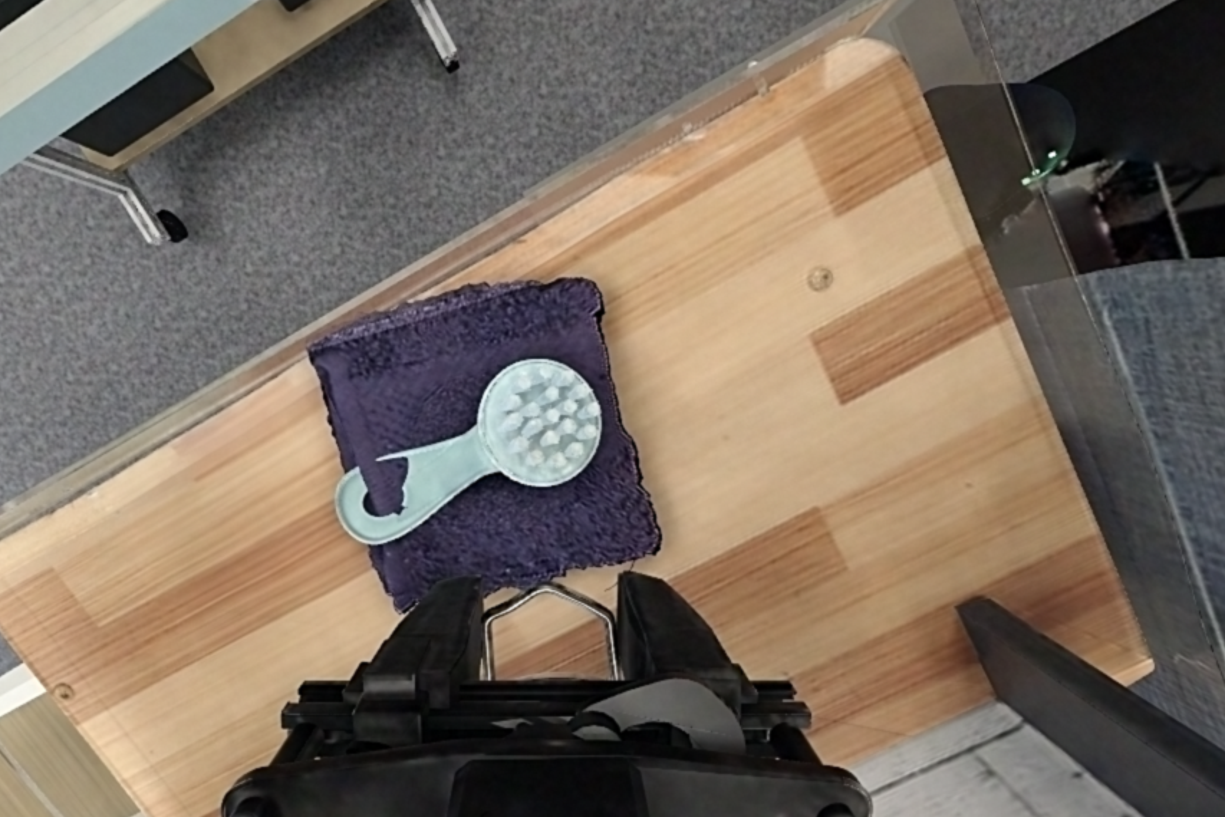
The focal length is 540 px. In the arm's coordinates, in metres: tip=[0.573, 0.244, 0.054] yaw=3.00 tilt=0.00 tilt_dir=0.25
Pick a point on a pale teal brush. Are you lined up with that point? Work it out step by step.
Pale teal brush: at (546, 437)
Spot straight below the gripper: (551, 546)
Error right in the picture: about -0.001 m
Error up in the picture: about 0.045 m
Picture right, in the arm's axes = (cos(yaw), sin(yaw)) = (cos(3.00), sin(3.00)) = (-0.990, 0.141)
Picture up, in the arm's axes = (-sin(yaw), cos(yaw)) = (-0.141, -0.990)
Move = error right * picture right + error up * picture up = -0.001 * (-0.990, 0.141) + 0.045 * (-0.141, -0.990) = (-0.005, -0.045) m
Target = tip + move = (0.573, 0.244) + (-0.005, -0.045) = (0.568, 0.199) m
Length of the move = sqrt((-0.005)^2 + (-0.045)^2) = 0.045 m
Lined up (within 0.02 m)? 0.045 >= 0.02, so no
